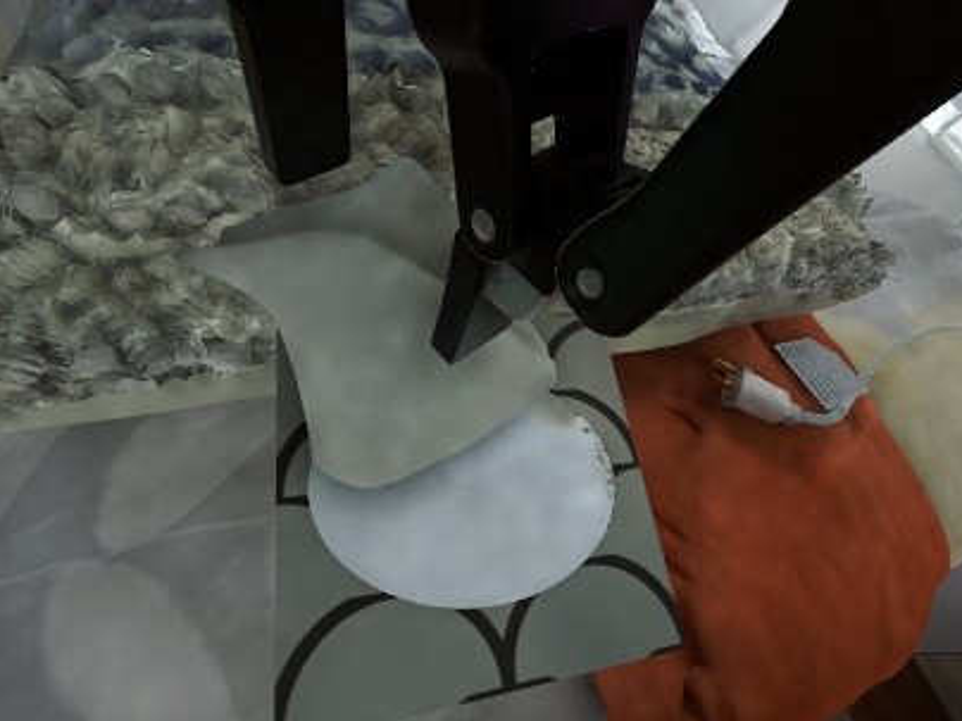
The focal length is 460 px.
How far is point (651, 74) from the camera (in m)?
0.248
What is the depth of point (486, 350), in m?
0.132
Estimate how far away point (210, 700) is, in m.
0.205
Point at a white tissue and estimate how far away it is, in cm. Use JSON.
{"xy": [358, 284], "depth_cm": 11.6}
